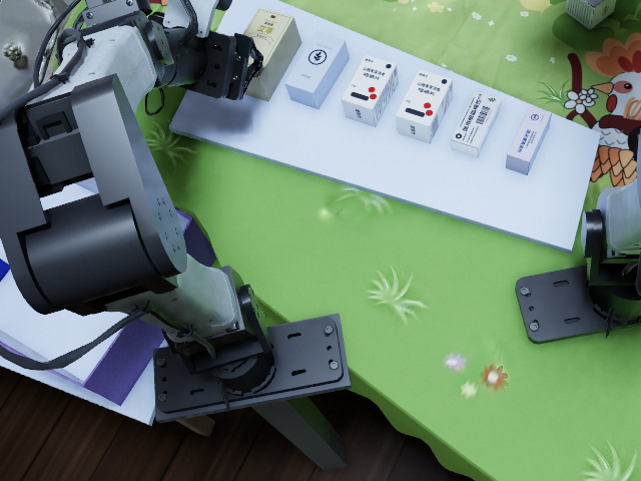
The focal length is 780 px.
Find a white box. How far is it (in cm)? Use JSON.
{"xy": [429, 115], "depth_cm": 86.2}
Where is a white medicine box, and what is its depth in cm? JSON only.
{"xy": [369, 86], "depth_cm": 89.3}
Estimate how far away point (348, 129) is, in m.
0.919
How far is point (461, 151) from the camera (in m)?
0.875
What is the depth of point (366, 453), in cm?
132.8
